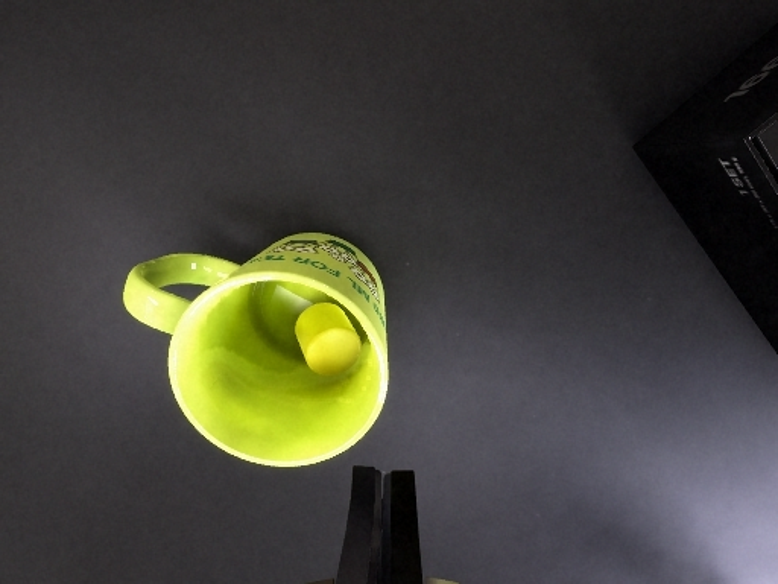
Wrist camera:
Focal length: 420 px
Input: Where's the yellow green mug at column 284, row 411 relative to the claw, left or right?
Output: Left
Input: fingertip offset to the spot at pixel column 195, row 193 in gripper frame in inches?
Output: Left 4.2 inches, up 2.5 inches, forward 6.3 inches
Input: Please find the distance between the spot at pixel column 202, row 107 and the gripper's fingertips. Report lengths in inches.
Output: 8.5 inches
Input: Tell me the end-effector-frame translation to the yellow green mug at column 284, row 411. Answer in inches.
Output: Left 1.9 inches, down 1.4 inches, forward 3.8 inches
